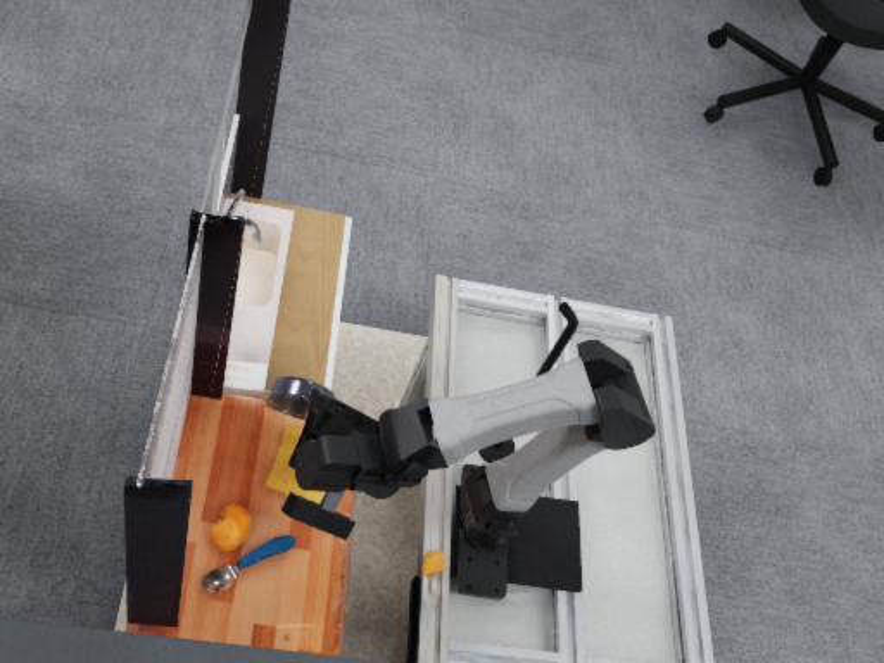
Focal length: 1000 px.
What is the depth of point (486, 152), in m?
2.658
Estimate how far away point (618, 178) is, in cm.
273.0
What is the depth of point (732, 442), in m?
2.323
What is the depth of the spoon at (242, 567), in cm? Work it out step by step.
Actual size ~ 13.8 cm
Edge pixels: (202, 588), (295, 540)
Apparent size = sqrt((295 - 202)**2 + (588 - 540)**2) = 105 px
Depth = focal length * actual size / apparent size = 1000 * 13.8 / 105 = 131.4 cm
